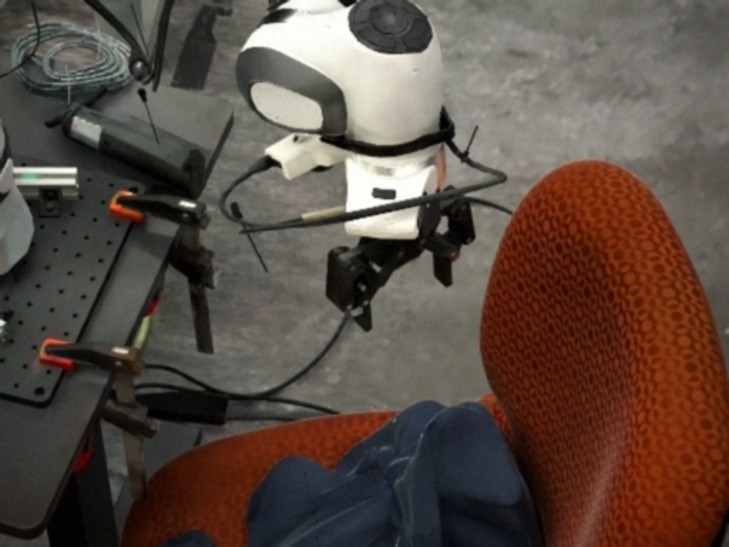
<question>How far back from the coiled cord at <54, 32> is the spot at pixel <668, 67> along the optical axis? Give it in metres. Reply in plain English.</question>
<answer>The difference in camera distance, the spot at pixel <668, 67> minus the coiled cord at <54, 32>, is 1.00 m.</answer>
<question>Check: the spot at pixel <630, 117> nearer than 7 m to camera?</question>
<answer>Yes.</answer>
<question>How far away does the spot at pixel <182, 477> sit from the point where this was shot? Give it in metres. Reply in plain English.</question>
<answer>The distance between the lens and the spot at pixel <182, 477> is 2.88 m.</answer>
